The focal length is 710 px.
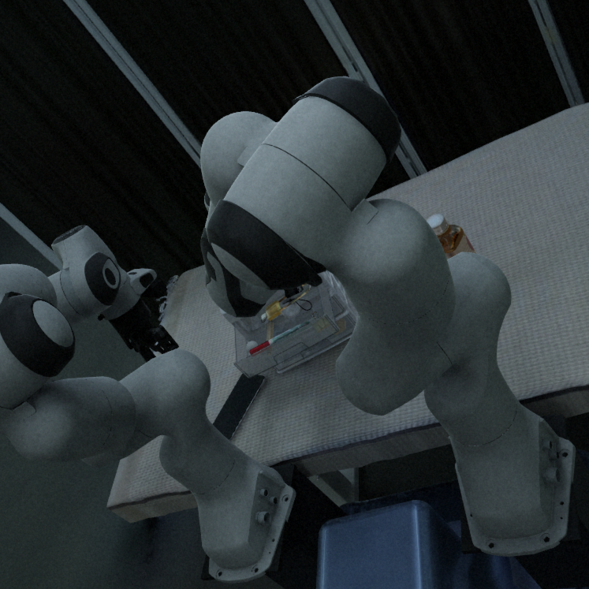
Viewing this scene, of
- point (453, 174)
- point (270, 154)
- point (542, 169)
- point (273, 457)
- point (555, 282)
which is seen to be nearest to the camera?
point (270, 154)

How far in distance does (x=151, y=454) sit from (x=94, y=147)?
869mm

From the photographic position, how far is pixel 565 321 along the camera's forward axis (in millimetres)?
1227

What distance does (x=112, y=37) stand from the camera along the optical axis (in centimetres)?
184.9

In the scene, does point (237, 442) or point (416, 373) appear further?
point (237, 442)

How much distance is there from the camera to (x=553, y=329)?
1231 mm

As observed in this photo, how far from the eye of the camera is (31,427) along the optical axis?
0.862 m

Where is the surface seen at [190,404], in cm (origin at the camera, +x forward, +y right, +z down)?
(111.1, -16.3, 17.2)

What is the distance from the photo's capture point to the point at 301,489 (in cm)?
137.0

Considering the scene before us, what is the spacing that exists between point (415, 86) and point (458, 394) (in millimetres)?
1345

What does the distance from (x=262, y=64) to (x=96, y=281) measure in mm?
1012

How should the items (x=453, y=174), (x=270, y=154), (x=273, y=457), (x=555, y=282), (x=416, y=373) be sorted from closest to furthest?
(x=270, y=154), (x=416, y=373), (x=555, y=282), (x=273, y=457), (x=453, y=174)

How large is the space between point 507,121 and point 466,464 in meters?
1.431

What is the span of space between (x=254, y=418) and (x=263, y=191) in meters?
0.946

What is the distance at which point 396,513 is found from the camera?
44.49 inches

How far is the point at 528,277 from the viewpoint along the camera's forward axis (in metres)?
1.336

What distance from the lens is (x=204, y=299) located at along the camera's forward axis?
1915 millimetres

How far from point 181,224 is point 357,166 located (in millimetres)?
1570

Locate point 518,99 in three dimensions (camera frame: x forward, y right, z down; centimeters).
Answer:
(212.4, 67.0, -58.3)

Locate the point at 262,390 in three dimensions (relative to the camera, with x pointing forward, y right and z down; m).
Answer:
(1.545, -0.070, 0.209)

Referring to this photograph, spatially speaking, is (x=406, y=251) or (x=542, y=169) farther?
(x=542, y=169)

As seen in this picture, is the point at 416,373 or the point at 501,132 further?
the point at 501,132

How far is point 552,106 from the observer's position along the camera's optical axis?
2.151 meters
